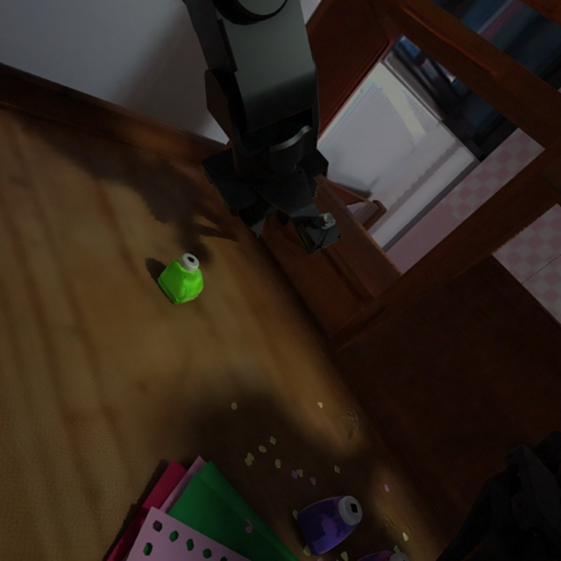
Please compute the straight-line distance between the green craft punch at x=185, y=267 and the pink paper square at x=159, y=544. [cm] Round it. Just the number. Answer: 19
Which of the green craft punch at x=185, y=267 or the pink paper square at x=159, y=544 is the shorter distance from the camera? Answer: pink paper square
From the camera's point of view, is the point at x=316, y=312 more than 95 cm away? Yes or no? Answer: no
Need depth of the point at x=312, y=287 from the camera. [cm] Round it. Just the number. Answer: 45
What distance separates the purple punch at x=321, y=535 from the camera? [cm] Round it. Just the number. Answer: 24
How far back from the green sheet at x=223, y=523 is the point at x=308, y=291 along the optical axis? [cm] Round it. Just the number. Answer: 24
